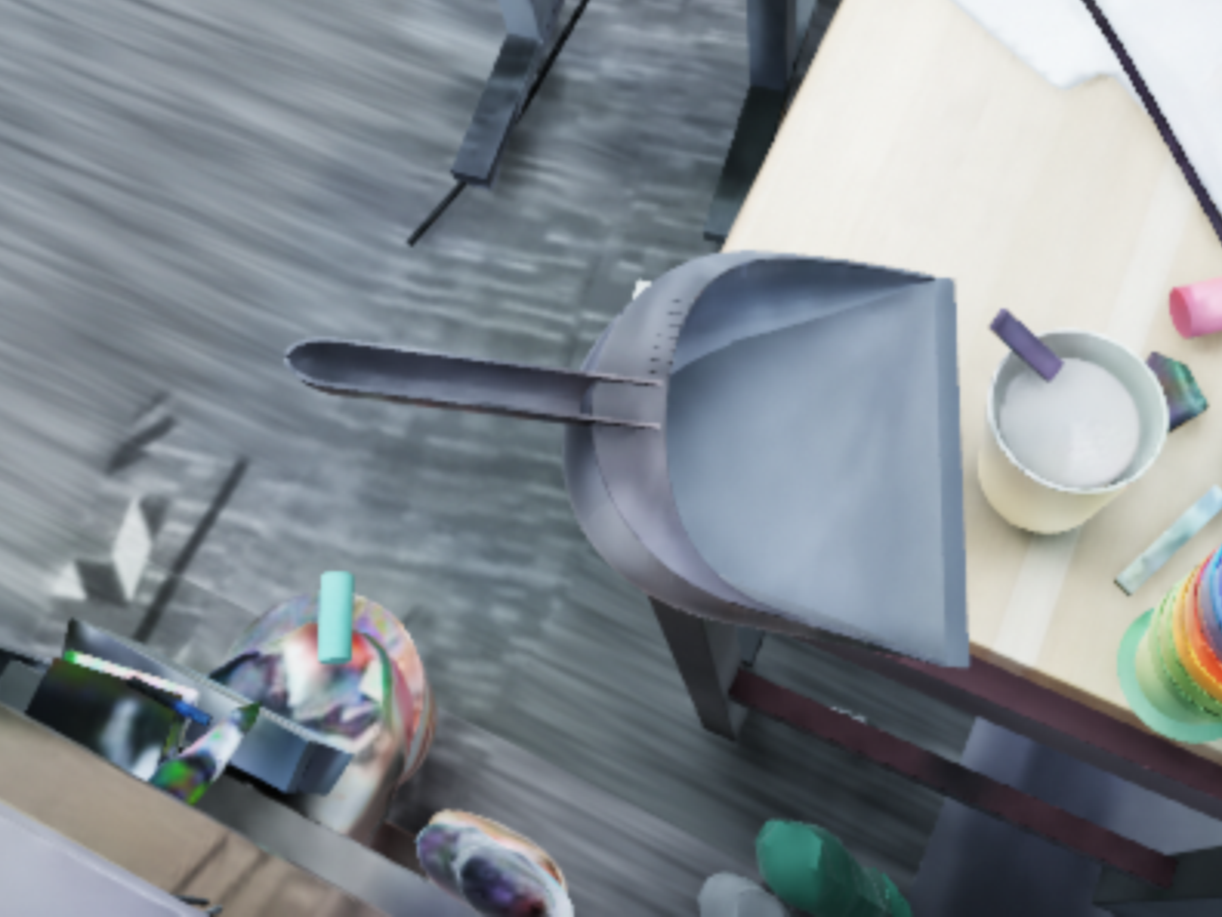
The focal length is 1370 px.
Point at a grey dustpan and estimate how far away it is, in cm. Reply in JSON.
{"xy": [714, 443], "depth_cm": 74.4}
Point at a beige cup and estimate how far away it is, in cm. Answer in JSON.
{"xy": [998, 464], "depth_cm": 79.4}
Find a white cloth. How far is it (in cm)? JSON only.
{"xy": [1127, 16], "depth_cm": 100.9}
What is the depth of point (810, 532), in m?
0.720
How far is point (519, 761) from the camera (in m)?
1.810
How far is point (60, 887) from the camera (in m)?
0.674
